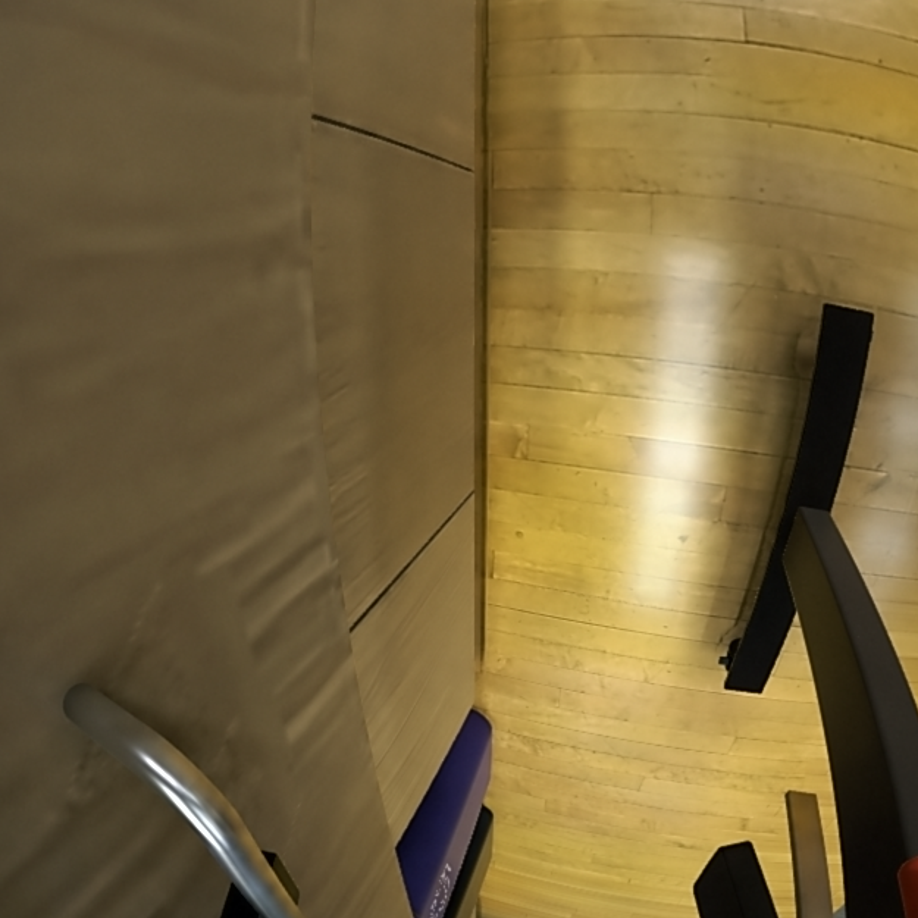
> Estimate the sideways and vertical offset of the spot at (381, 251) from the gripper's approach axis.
To line the gripper up with the spot at (381, 251) in its own frame, it should move 9.1 centimeters left and 11.7 centimeters up.
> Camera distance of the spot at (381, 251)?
The depth at the spot at (381, 251) is 44.3 centimeters.
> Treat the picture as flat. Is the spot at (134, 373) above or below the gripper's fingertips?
In the picture, the spot at (134, 373) is above the gripper's fingertips.
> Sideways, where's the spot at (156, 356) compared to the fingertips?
Measured sideways from the fingers, the position of the spot at (156, 356) is 5.4 centimeters left.
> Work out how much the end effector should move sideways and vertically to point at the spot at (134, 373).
Lining up the fingers on the spot at (134, 373) means moving them 5.6 centimeters left and 9.5 centimeters up.
